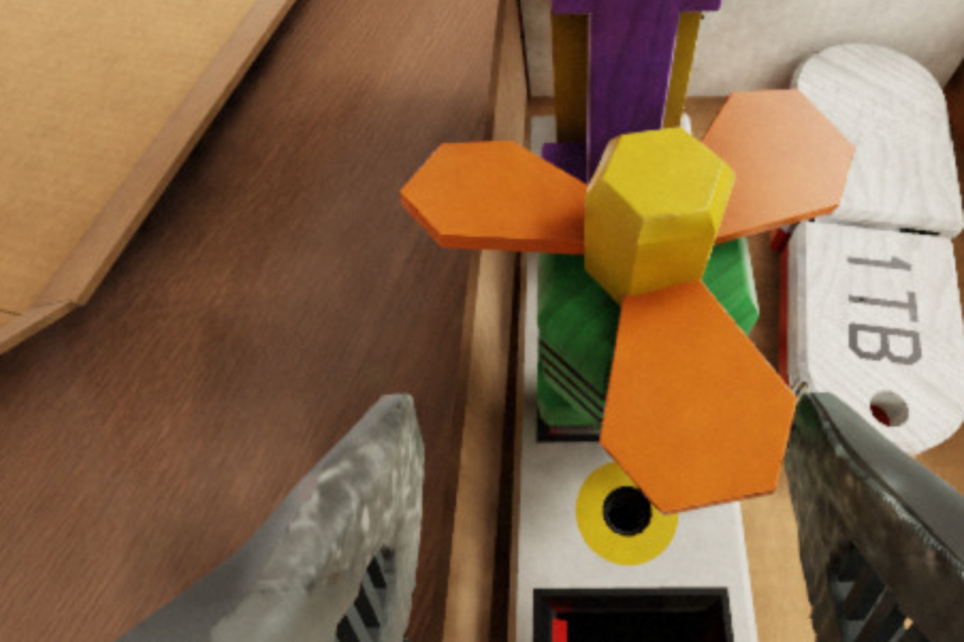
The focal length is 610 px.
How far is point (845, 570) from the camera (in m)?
0.080
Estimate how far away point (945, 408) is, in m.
0.159
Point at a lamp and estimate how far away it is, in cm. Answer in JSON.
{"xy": [617, 79], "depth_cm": 11.9}
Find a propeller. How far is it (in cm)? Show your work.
Pixel: (700, 410)
Edge pixels: (620, 134), (687, 511)
Span in pixels = √((687 − 620)² + (511 − 134)²) = 383 px
Real span ≈ 4.9 cm
Depth = focal length × real span ÷ span in pixels = 610 × 4.9 ÷ 383 = 7.8 cm
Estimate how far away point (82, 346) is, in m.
0.201
